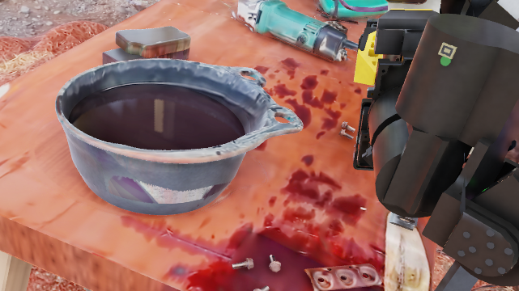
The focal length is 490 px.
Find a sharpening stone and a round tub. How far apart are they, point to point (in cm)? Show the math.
Sharpening stone: pixel (143, 48), depth ≈ 77.5 cm
Round tub: pixel (183, 132), depth ≈ 56.6 cm
Offset in the image plane ≈ 18.7 cm
Depth offset = 77.5 − 56.6 = 20.9 cm
Total distance = √(offset in the image plane² + depth offset²) = √(18.7² + 20.9²) = 28.0 cm
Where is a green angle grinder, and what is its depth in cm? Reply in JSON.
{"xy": [325, 42], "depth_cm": 92.3}
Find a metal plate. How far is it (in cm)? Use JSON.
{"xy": [332, 282], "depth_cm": 50.2}
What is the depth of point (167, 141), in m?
0.55
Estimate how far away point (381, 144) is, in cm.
35.1
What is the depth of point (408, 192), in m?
0.33
